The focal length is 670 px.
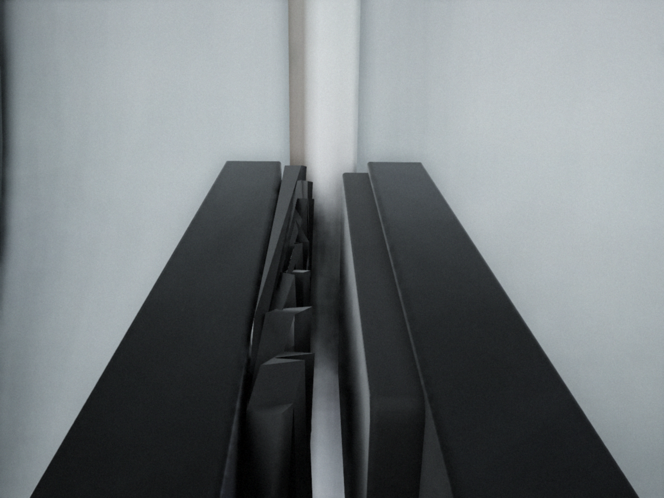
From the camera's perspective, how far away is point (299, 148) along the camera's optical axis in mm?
82

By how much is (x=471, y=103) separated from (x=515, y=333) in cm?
6.5

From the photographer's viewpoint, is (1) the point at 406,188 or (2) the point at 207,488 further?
(1) the point at 406,188

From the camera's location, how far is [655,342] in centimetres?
10.6

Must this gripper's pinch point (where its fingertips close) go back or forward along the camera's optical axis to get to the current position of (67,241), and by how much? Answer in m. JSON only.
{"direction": "forward", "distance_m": 0.018}

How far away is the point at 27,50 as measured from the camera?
0.317 feet

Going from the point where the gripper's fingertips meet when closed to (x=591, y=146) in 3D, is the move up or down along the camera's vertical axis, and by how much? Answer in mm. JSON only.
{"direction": "up", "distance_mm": 19}

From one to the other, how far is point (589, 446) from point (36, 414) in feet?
0.315

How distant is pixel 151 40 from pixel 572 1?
62 millimetres

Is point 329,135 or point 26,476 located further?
point 26,476

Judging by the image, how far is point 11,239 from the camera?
0.101 metres

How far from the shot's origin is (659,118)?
0.330ft

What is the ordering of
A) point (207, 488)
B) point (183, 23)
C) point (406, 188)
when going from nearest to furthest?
point (207, 488) < point (406, 188) < point (183, 23)

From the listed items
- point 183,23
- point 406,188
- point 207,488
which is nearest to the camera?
point 207,488

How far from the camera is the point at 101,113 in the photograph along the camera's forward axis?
9.8 centimetres

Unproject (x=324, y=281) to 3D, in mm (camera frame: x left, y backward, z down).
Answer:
(1, -84, 4)

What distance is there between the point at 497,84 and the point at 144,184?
5.5 cm

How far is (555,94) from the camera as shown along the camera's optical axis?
0.100 metres

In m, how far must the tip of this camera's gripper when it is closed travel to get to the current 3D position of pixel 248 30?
0.039

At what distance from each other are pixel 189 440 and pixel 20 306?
8.2 centimetres

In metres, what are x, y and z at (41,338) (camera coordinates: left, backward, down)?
(0.045, -0.103, 0.014)

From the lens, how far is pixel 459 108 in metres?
0.100

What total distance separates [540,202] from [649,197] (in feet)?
0.055

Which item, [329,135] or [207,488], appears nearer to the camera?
[207,488]

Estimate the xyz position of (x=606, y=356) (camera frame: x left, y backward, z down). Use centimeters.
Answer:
(-4.4, -10.6, 1.7)

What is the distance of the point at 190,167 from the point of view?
10.0 cm

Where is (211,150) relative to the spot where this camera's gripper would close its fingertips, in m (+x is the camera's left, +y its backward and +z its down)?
(0.017, -0.017, -0.018)
